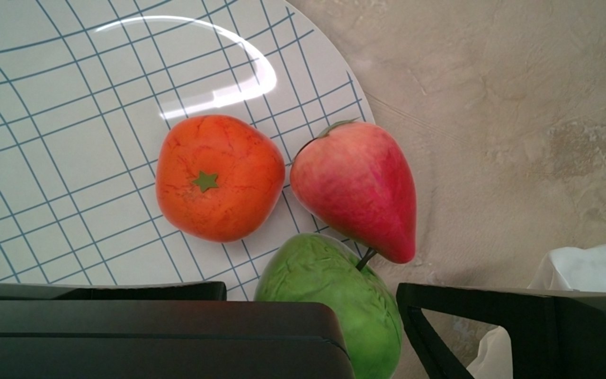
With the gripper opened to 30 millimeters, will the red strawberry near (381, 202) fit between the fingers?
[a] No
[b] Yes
a
